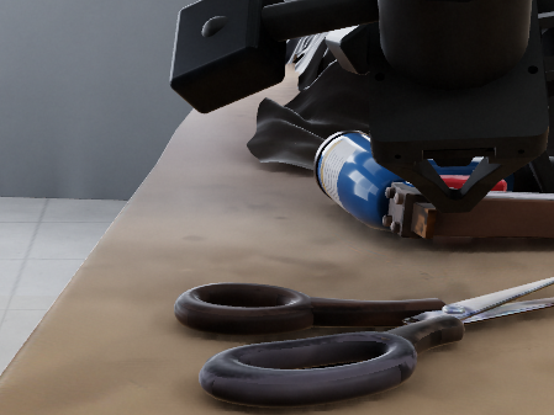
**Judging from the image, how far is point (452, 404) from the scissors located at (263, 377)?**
distance from point (452, 404) to the scissors located at (263, 377) is roughly 5.9 cm

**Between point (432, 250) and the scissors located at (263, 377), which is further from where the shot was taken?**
Of the pair the scissors located at (263, 377) and point (432, 250), the one farther out is point (432, 250).

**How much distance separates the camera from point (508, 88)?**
From the lens, point (508, 88) is about 39.9 cm away.

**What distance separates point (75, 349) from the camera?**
Looking through the camera, point (75, 349) is about 37.1 cm away.

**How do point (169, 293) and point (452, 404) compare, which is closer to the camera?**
Of point (169, 293) and point (452, 404), the shallower in depth is point (452, 404).

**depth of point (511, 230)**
The depth of point (511, 230) is 52.5 cm.

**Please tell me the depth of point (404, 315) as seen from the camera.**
The depth of point (404, 315) is 39.7 cm.

